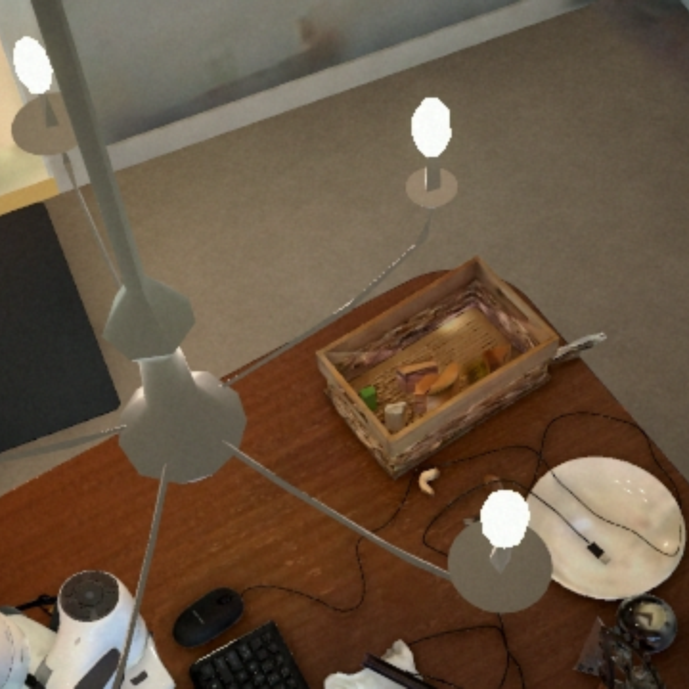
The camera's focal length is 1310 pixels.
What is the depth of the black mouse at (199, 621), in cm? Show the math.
Physical span ≈ 11.3 cm
Edge pixels: (174, 639), (240, 595)
Apparent span = √((240 - 174)² + (639 - 595)²) = 79 px
Distance = focal length × physical span / apparent span = 1310 × 11.3 / 79 = 187.4 cm
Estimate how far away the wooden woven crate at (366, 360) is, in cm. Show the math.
Physical span ≈ 32.2 cm
Edge pixels: (346, 421), (528, 305)
Apparent span = √((528 - 346)² + (421 - 305)²) = 216 px
Distance = focal length × physical span / apparent span = 1310 × 32.2 / 216 = 195.3 cm
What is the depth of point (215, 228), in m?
3.254
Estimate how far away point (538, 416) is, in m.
1.990
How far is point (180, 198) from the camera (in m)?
3.322
